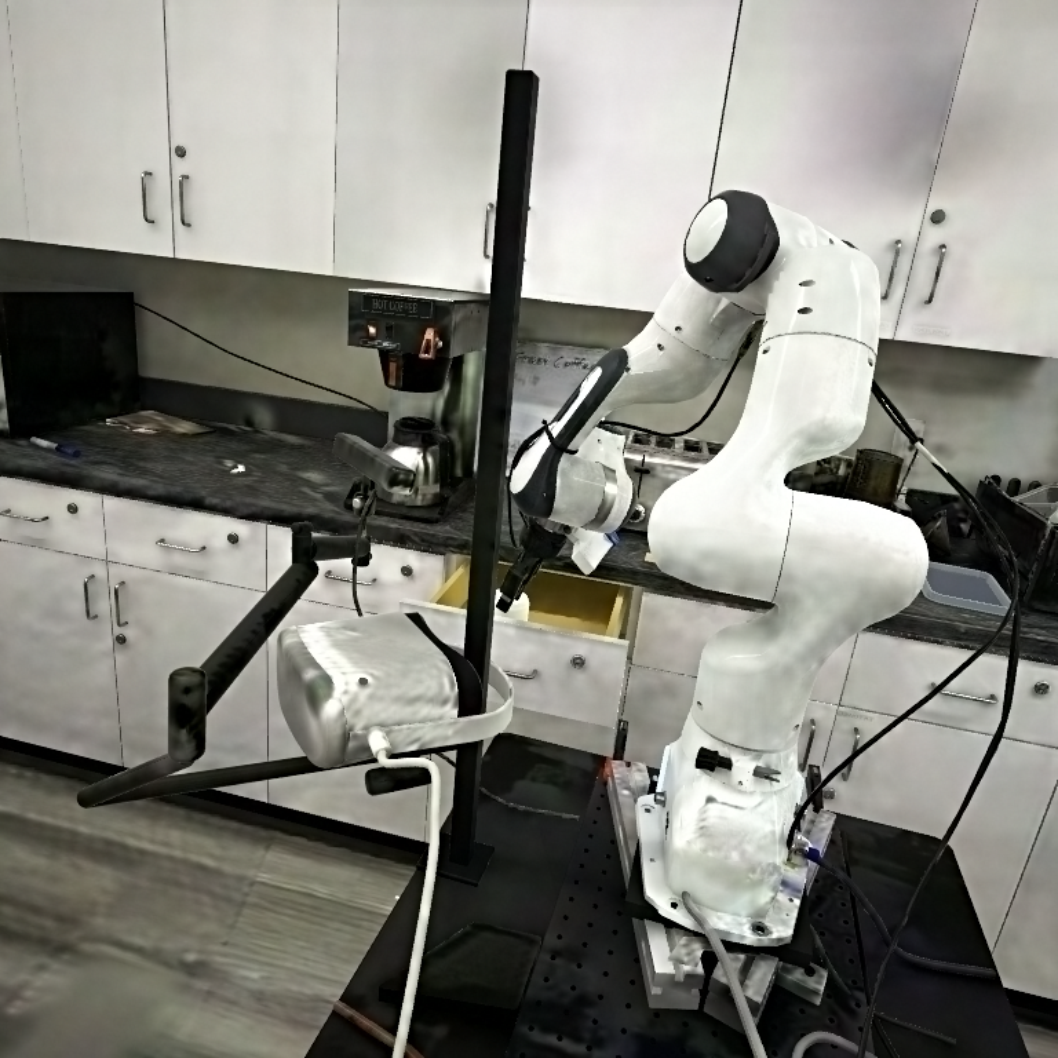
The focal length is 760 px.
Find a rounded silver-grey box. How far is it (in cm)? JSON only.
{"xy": [422, 675], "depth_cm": 68.9}
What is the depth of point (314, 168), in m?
1.664
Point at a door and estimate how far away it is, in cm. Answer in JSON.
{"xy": [102, 101], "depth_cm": 172.1}
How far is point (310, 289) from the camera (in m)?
2.087
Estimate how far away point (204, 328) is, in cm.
218.9
